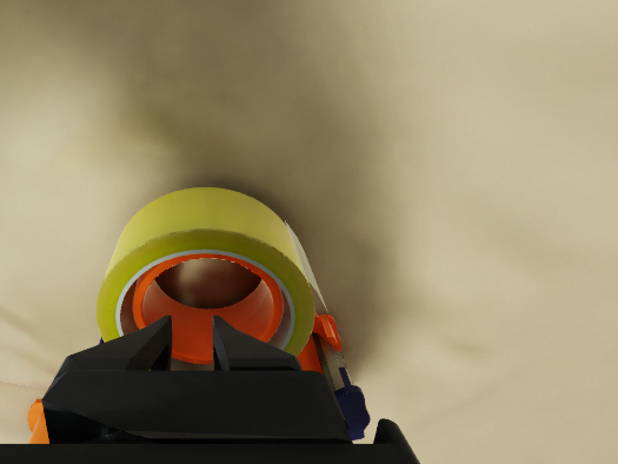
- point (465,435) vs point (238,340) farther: point (465,435)
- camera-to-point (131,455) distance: 0.065 meters
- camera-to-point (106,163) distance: 0.164 meters
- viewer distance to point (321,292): 0.231 meters
